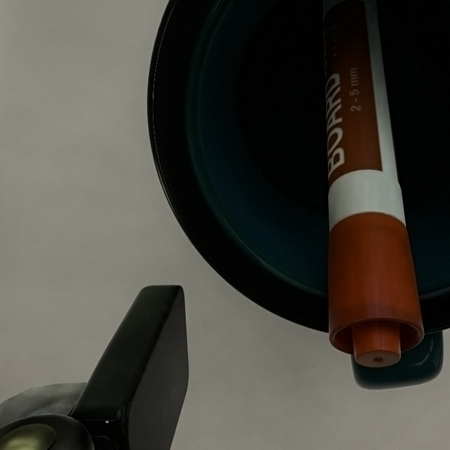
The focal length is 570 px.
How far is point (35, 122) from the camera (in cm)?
21.8
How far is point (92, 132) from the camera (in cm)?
21.9
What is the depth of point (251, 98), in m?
0.20
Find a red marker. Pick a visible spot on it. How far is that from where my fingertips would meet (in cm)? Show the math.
Where the fingertips would meet: pixel (332, 320), depth ≈ 10.9 cm
Red marker: pixel (358, 149), depth ≈ 13.7 cm
Ahead = object depth − fingertip depth = 13.7 − 10.9 = 2.8 cm
Right of the fingertips ≈ 0.8 cm
Down from the fingertips ≈ -3.6 cm
Straight-line distance = √(ahead² + right² + down²) = √(2.8² + 0.8² + (-3.6)²) = 4.6 cm
